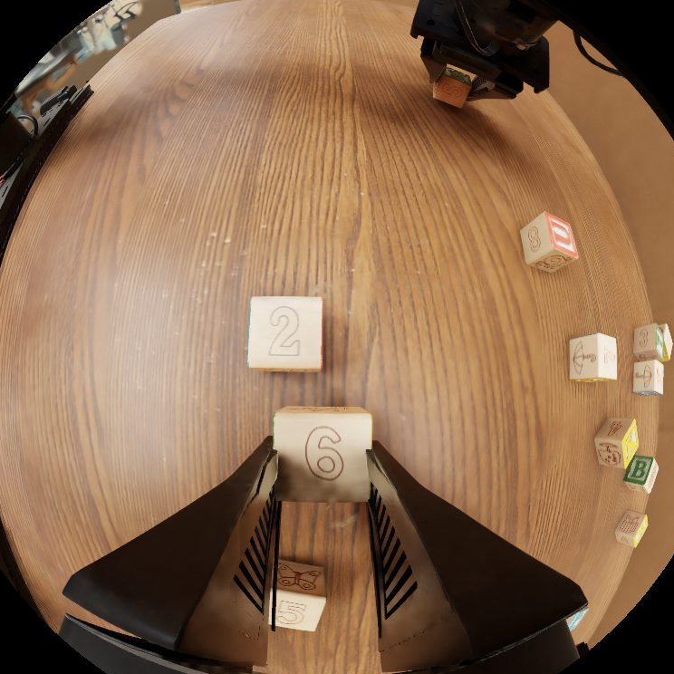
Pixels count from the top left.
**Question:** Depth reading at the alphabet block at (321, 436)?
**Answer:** 8.0 cm

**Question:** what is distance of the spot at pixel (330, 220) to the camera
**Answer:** 15.4 cm

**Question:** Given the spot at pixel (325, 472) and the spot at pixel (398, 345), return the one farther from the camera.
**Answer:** the spot at pixel (398, 345)

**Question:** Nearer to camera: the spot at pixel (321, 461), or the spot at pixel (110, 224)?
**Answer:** the spot at pixel (321, 461)

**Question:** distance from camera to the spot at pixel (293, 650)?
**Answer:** 10.2 cm

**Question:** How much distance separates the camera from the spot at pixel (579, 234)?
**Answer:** 18.1 cm

